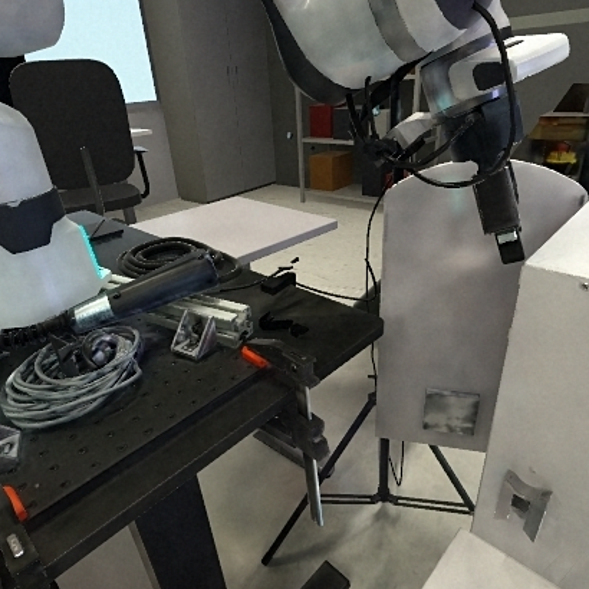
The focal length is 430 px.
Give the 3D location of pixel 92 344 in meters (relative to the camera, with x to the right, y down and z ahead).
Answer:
(-0.217, 0.054, 0.459)

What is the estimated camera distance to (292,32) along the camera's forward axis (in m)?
0.38

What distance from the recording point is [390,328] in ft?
2.32

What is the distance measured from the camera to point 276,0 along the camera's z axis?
37.5 cm

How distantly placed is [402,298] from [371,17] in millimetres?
418

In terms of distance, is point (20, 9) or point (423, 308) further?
point (423, 308)

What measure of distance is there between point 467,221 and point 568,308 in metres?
0.25

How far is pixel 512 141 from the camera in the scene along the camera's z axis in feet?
1.10

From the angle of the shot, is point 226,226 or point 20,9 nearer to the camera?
point 20,9

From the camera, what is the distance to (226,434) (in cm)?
39.9

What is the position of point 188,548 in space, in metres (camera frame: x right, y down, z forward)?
(-0.131, 0.314, 0.525)

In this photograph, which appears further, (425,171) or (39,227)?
(425,171)

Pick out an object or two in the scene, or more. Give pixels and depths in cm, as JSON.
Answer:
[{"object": "coiled gray cable", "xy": [22, 417], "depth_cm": 40.5}]

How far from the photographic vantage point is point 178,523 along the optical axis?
1.643 feet

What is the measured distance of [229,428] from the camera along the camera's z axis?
40.5 cm

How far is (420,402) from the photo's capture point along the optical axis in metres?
0.76

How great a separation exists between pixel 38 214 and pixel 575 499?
652mm

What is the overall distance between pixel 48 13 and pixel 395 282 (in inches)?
21.39
